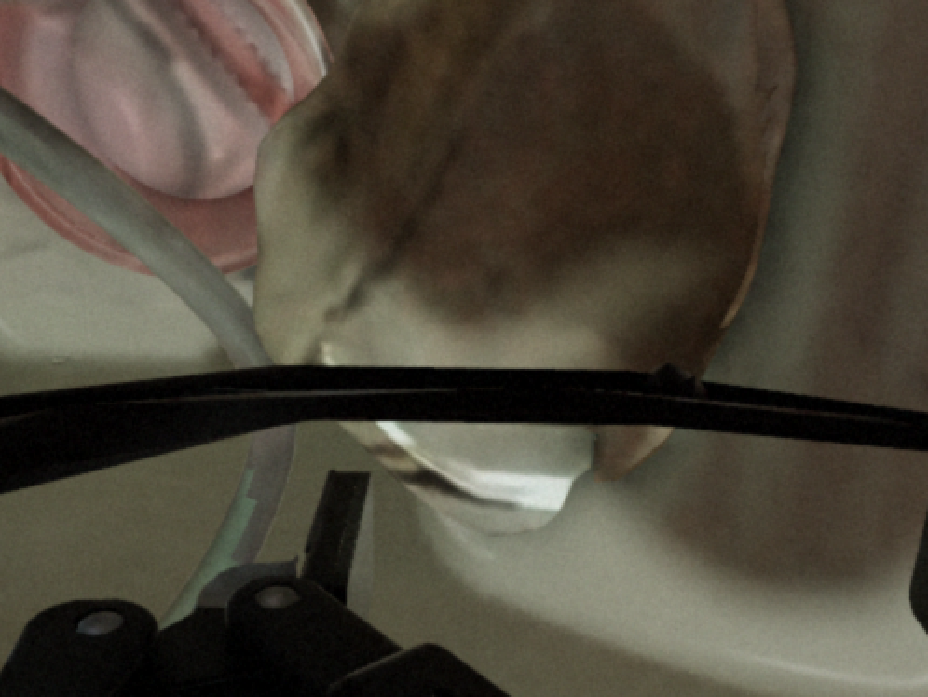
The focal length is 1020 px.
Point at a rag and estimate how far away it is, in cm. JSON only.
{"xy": [578, 176], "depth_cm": 26.0}
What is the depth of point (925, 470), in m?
0.292
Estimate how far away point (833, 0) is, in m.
0.252
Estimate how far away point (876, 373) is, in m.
0.286
